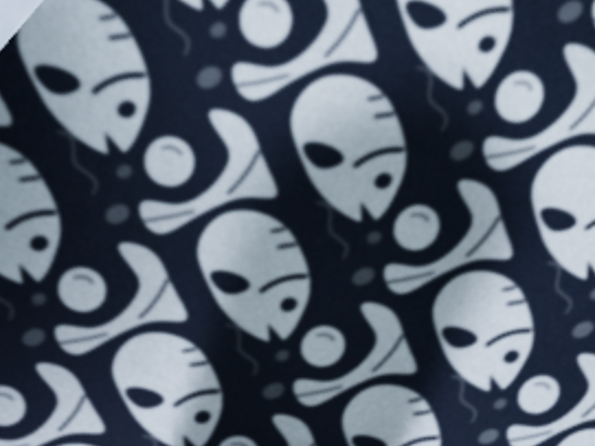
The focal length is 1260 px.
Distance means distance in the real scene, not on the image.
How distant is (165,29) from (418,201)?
3.20 inches

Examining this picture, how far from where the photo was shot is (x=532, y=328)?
354 millimetres

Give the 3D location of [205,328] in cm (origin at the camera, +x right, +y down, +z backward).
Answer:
(-2.5, 2.8, -33.5)

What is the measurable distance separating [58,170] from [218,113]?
0.135ft

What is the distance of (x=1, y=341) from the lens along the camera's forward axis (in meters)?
0.33

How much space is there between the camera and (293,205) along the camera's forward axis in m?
0.32

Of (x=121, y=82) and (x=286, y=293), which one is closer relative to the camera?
(x=121, y=82)

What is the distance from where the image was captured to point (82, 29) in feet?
0.93

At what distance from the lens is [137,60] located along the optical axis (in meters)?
0.29

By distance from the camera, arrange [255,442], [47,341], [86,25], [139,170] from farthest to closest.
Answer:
1. [255,442]
2. [47,341]
3. [139,170]
4. [86,25]

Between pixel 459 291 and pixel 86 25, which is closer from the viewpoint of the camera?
pixel 86 25

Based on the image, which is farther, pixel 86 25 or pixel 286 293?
pixel 286 293

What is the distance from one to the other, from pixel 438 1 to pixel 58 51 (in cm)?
8.9

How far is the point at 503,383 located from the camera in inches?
14.29

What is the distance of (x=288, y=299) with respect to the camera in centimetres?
33.5

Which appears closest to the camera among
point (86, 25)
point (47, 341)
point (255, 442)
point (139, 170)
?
point (86, 25)

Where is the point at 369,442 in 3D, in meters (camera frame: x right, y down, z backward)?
(0.021, 0.063, -0.366)

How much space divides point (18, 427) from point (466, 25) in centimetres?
16.0

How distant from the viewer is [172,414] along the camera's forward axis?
1.144ft

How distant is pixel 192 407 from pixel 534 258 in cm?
10.1

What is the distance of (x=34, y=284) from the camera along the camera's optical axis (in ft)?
1.04

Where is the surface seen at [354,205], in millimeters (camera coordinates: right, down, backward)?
(14, -4, -323)

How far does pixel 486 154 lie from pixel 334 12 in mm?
58
